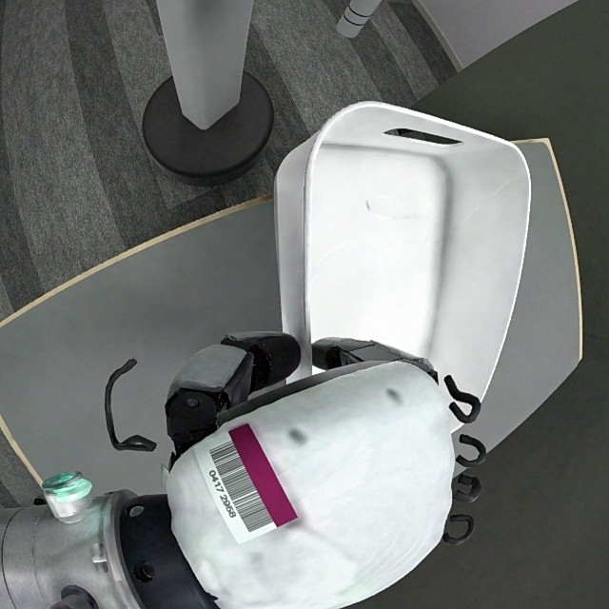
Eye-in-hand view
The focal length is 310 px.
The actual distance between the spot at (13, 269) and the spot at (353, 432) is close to 148.2 centimetres.
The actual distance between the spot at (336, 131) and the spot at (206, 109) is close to 74.5 centimetres.
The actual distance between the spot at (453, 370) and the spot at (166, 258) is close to 35.8 centimetres.
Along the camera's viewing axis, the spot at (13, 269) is 86.8 centimetres out.
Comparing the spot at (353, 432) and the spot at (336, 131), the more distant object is the spot at (336, 131).
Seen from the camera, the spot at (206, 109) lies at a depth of 70.0 centimetres.
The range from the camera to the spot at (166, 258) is 33.4 centimetres.
